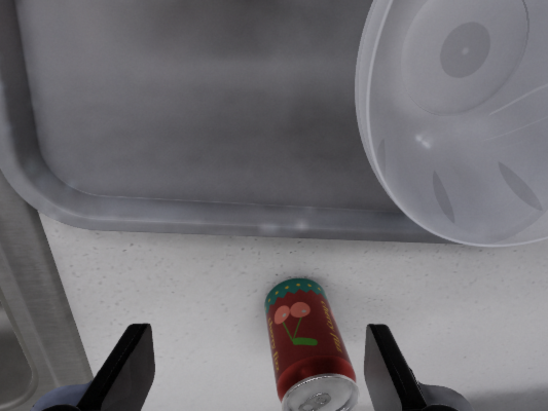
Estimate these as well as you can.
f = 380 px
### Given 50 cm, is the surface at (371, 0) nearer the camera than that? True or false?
true

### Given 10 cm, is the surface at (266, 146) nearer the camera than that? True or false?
false

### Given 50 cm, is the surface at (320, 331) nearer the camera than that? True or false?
true

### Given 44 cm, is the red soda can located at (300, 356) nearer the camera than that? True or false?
true

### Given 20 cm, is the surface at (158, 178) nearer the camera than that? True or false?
false

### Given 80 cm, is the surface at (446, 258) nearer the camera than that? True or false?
true

